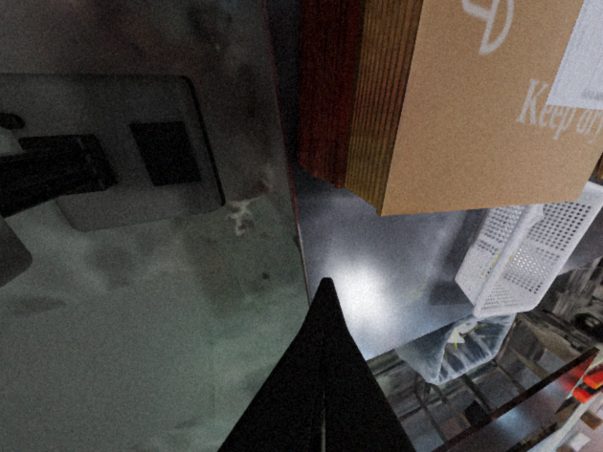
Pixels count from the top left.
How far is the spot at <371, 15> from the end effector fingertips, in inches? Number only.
8.1
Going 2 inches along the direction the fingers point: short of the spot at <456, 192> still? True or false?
True.
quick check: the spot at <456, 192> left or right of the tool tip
right
